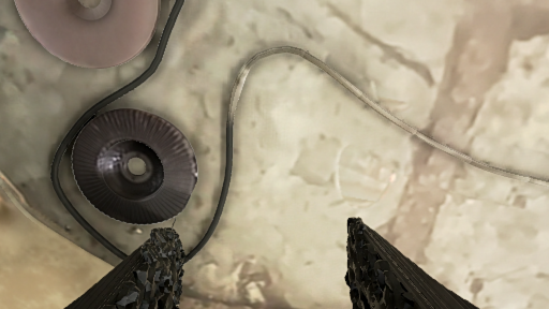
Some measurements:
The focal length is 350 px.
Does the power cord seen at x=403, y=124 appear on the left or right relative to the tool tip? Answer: Right, that's it.
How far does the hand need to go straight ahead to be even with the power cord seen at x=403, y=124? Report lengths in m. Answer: About 0.188 m.
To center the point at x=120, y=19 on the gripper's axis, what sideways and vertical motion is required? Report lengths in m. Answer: In the gripper's own frame, pointing the fingers straight at the point at x=120, y=19 calls for a shift of 0.106 m to the left and 0.021 m up.
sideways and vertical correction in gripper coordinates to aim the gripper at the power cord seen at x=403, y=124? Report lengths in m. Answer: The alignment correction needed for the power cord seen at x=403, y=124 in the gripper's frame is 0.118 m to the right and 0.060 m down.
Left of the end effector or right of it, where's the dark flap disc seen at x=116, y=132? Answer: From what I can see, left.
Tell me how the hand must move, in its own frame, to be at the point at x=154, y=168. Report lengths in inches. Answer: Using the gripper's own axes, the move from the fingertips to the point at x=154, y=168 is 3.7 in to the left, 3.9 in down and 7.3 in forward.
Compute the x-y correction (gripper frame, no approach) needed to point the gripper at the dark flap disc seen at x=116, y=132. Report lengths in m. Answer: The alignment correction needed for the dark flap disc seen at x=116, y=132 in the gripper's frame is 0.119 m to the left and 0.060 m down.
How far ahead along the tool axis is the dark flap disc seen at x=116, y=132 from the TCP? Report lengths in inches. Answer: About 7.2 in.
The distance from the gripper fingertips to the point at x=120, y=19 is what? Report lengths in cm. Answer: Looks like 23.6 cm.
